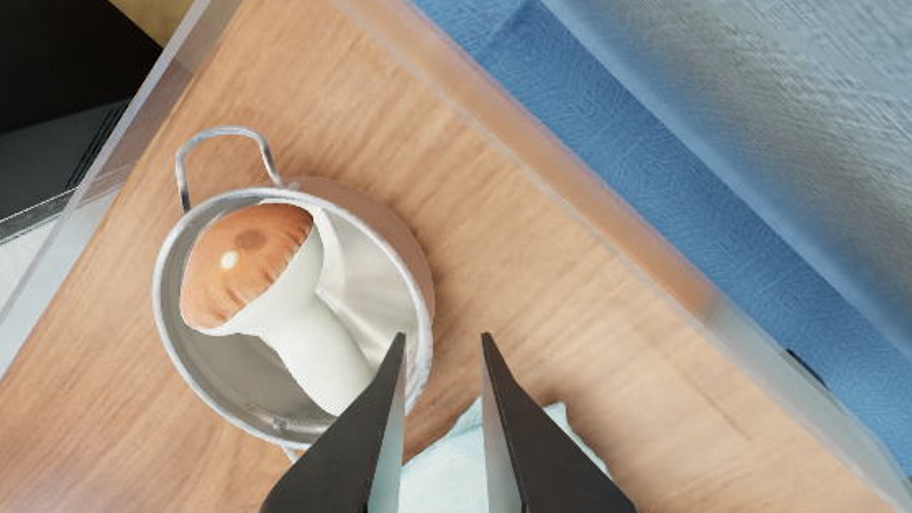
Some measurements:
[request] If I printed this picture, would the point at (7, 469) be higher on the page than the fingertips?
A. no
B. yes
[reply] A.
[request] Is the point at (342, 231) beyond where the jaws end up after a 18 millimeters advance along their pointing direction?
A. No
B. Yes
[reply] B.
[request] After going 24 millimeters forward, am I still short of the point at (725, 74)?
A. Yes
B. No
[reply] A.
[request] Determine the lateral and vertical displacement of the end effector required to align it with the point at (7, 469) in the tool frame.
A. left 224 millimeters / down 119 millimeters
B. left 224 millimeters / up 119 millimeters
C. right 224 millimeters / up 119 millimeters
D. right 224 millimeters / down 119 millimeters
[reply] A.
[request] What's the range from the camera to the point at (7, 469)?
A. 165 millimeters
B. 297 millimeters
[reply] B.
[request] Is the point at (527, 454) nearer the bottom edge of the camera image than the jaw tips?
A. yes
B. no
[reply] A.
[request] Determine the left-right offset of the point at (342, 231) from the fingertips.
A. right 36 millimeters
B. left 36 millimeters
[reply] B.
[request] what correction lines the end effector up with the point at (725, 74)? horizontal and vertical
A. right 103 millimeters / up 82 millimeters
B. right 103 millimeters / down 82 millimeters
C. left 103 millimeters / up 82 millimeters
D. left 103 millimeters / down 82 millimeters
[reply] A.
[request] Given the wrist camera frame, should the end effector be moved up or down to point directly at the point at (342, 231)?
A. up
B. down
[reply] A.
